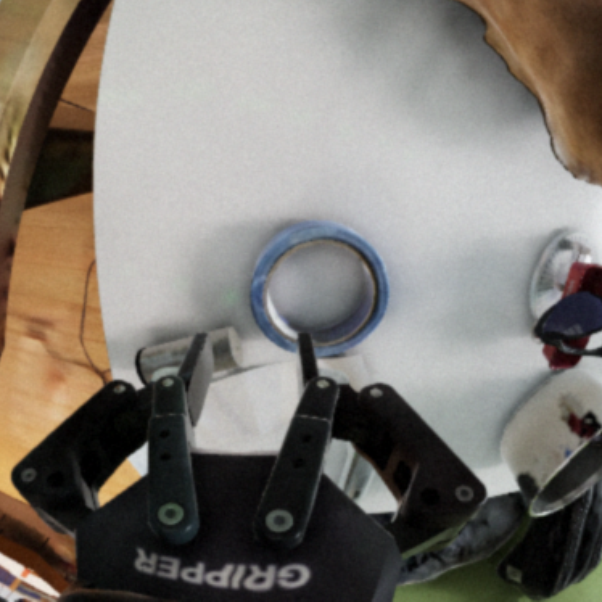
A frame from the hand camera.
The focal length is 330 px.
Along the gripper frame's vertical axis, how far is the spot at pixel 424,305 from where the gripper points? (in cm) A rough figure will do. down by 2 centimetres
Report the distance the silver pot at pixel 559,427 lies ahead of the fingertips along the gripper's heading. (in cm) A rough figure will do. 2 centimetres
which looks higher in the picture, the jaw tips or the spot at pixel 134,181 the spot at pixel 134,181
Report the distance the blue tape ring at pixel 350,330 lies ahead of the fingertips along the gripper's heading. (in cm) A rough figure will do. 7 centimetres
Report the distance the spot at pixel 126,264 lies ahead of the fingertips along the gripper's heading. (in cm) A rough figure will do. 9 centimetres
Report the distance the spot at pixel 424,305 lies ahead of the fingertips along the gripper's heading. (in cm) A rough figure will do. 9 centimetres
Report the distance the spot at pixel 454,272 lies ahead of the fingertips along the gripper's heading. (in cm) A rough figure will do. 9 centimetres
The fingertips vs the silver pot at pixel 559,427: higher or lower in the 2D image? higher
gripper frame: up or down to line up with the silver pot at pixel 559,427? down
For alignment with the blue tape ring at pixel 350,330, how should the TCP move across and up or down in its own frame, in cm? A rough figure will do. right by 6 centimetres and down by 3 centimetres
